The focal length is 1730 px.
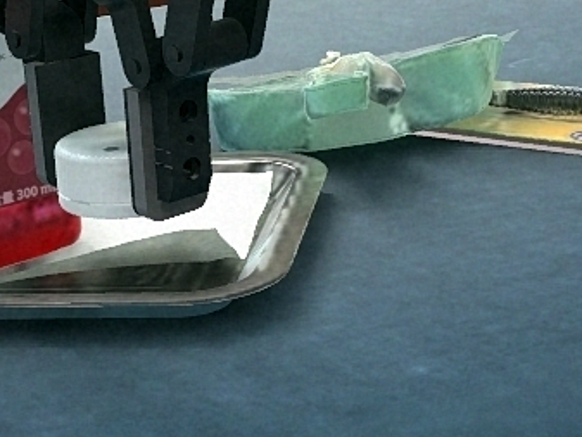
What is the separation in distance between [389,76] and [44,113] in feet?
0.856

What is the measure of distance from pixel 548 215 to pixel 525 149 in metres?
0.099

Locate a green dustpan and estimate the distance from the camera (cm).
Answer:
[453, 88], 78.3 cm

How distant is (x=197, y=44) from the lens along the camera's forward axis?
435mm

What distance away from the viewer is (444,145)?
31.68 inches

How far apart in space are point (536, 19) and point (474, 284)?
47.4 centimetres

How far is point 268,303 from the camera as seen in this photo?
2.030 feet

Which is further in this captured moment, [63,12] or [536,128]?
[536,128]

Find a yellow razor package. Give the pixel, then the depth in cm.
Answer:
(558, 113), 81.7 cm

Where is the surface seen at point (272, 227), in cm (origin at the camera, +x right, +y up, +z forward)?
(-0.7, -0.3, 66.2)

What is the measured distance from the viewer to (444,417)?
0.517 meters

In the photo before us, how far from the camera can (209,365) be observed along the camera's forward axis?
566mm

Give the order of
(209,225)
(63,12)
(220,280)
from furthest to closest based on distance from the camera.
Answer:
(209,225), (220,280), (63,12)

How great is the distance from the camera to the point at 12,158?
2.132 feet

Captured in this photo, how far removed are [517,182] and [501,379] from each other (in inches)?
8.41

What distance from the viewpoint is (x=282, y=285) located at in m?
0.635

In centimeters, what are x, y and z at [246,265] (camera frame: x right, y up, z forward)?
(-1.7, -1.7, 65.0)

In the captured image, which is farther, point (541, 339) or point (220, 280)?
point (220, 280)

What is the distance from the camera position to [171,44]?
1.448 ft
